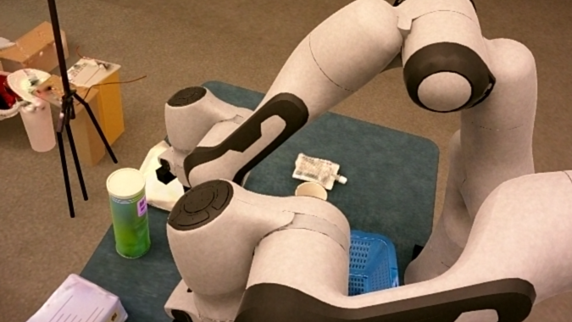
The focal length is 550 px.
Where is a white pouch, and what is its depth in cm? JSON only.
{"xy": [325, 170], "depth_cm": 138.3}
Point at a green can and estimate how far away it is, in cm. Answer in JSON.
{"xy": [130, 209], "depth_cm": 104.1}
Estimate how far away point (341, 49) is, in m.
0.75
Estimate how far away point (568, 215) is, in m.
0.48
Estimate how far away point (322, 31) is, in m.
0.77
